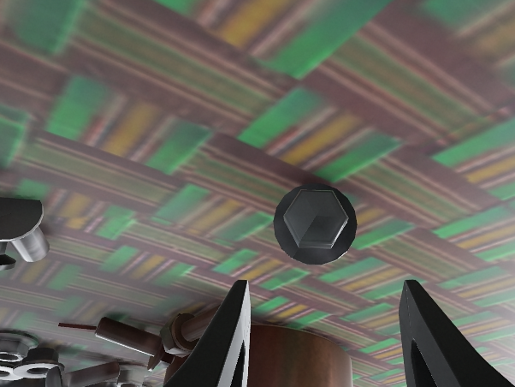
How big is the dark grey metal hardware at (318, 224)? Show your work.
Physical size: about 2.5 cm
Edges: (273, 224), (357, 224)
Size in pixels = 357 - 273 = 84 px
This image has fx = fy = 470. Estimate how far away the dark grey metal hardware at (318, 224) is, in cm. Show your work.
Distance = focal length * physical size / size in pixels = 470 * 2.5 / 84 = 14.0 cm
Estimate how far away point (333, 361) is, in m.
0.258
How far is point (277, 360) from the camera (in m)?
0.240
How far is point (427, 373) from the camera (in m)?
0.116
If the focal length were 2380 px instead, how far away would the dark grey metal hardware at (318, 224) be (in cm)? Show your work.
Distance = focal length * physical size / size in pixels = 2380 * 2.5 / 84 = 70.8 cm
